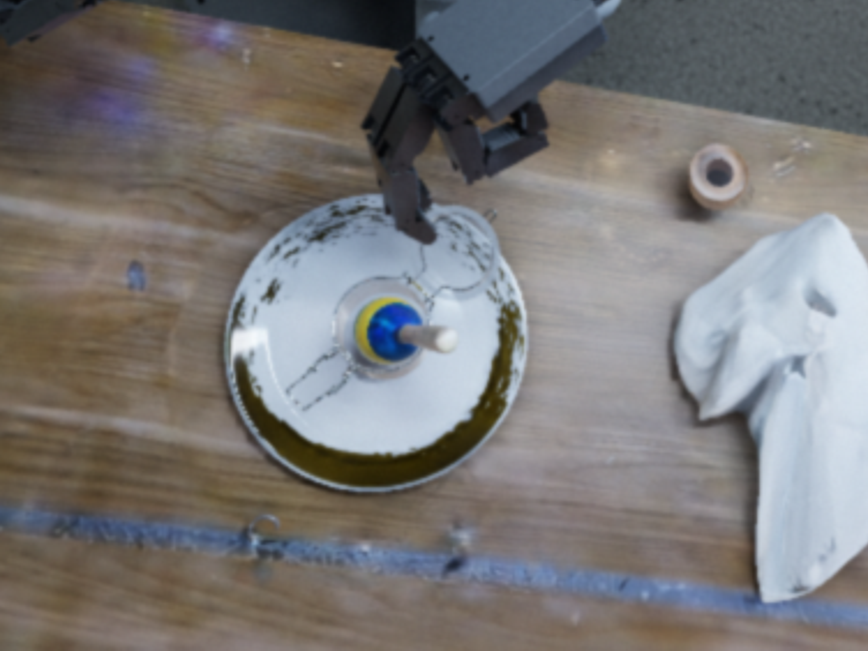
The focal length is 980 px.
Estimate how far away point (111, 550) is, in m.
0.809
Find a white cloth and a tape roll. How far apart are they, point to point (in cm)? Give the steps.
White cloth: pixel (806, 328), depth ~ 84.4 cm
Tape roll: pixel (726, 185), depth ~ 89.3 cm
Difference across the image ~ 14.0 cm
Depth difference = 89.3 - 84.4 = 4.9 cm
Total distance = sqrt(difference across the image**2 + depth difference**2) = sqrt(14.0**2 + 4.9**2) = 14.8 cm
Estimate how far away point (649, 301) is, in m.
0.917
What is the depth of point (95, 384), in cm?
84.1
